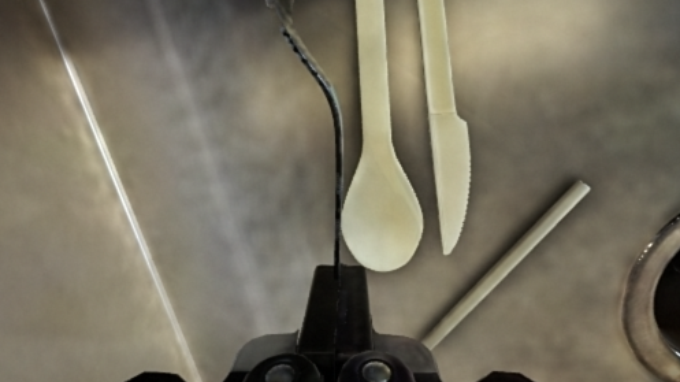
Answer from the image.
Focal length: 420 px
Guess how far the pale spoon at pixel (368, 223) is from the lens. (in inches) Leave out the unit.
7.6
My hand camera: how far up or down to the pale plastic knife at pixel (449, 137) from my aim (inches)? Leave out the unit. Use signs: + is down.
-1.2
Is the pale long stick at pixel (437, 337) on the gripper's line, within 1.8 in? Return a boolean.
False
hand lined up w/ the pale spoon at pixel (368, 223) to within 1 in? Return a boolean.
True
What's the horizontal offset of the pale plastic knife at pixel (449, 137) from the tool tip in this view (inches)? Leave out the unit. Use signs: + is right.
1.8
Compute the depth of the pale long stick at pixel (437, 337) in camera coordinates. (in inches) Leave out the unit.
8.1
If we only count the gripper's forward direction, how far is the pale plastic knife at pixel (449, 137) from the fingertips (inches)? Leave out the unit.
3.1
